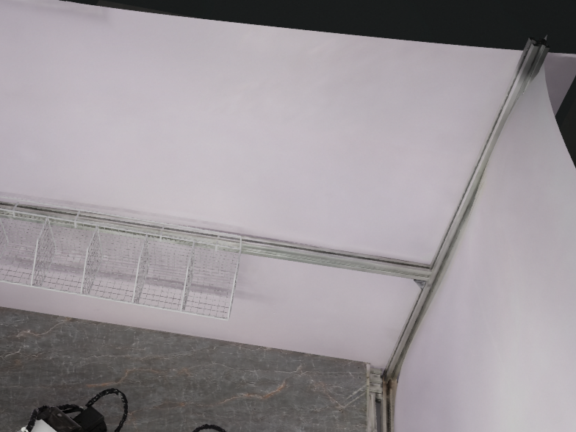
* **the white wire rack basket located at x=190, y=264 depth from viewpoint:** 153 centimeters
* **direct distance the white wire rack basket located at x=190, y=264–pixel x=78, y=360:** 44 centimeters
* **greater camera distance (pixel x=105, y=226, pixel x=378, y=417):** Pixel x=378, y=417
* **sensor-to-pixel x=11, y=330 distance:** 174 centimeters
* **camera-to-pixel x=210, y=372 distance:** 174 centimeters
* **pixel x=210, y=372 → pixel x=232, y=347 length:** 10 centimeters
